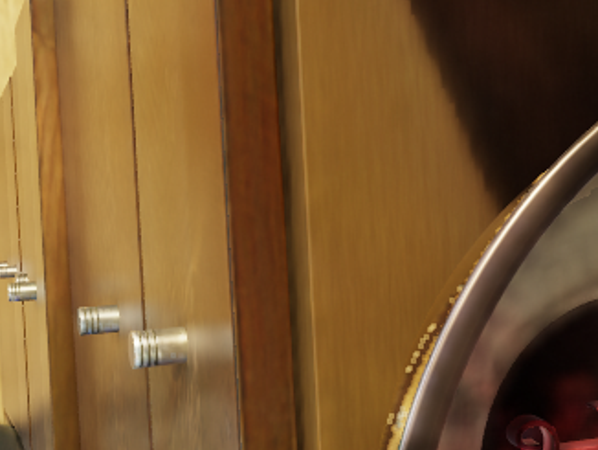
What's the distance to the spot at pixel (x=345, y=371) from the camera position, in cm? about 26.2 cm
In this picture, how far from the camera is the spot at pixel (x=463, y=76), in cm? about 27.4 cm
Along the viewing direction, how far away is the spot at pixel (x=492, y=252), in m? about 0.162 m
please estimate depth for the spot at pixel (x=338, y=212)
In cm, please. about 26.2 cm
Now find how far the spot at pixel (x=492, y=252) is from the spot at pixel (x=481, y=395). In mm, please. about 90 mm
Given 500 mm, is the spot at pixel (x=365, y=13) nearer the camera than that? yes
